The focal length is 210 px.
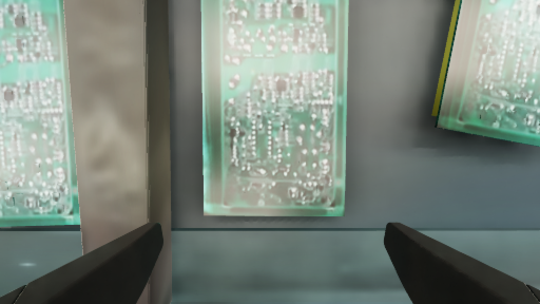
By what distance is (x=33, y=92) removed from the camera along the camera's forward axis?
0.396ft

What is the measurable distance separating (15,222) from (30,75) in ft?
0.282

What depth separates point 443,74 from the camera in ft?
0.467

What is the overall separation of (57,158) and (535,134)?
27.9 cm

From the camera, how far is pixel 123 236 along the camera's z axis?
6.8 centimetres

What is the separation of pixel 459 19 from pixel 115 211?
0.222 meters

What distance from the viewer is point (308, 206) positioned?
0.406 ft

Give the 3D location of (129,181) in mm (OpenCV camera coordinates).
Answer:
(-77, 16, 115)

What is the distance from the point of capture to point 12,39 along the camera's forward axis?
0.392 ft

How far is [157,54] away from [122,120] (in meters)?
0.044

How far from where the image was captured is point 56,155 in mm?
122

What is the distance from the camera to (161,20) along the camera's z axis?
0.129m

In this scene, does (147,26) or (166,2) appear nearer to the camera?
(147,26)

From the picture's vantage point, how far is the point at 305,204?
124 millimetres

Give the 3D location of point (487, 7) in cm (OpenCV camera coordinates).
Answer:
(12.4, -8.2, 12.0)
